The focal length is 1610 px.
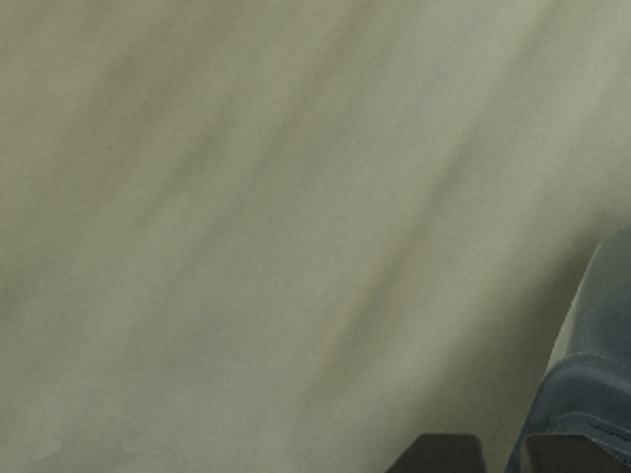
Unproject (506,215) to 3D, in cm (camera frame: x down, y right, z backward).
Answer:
(-0.2, 2.1, -17.8)

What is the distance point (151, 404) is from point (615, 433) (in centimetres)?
5.4

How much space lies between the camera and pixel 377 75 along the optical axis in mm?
186

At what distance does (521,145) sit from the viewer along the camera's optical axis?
18.2 cm

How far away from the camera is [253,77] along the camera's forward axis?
7.31 inches

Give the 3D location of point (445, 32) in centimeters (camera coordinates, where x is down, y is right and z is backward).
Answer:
(-2.4, 1.5, -18.9)

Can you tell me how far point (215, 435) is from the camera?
16.5cm

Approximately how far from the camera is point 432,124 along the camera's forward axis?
0.183 meters

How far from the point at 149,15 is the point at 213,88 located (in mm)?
13

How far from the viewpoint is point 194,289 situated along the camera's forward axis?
0.173m

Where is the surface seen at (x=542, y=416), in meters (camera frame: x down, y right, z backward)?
(0.015, 0.019, -0.136)

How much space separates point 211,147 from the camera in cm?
18.1

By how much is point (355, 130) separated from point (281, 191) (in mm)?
12

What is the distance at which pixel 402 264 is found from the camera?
0.175 meters

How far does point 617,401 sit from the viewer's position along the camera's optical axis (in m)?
0.134
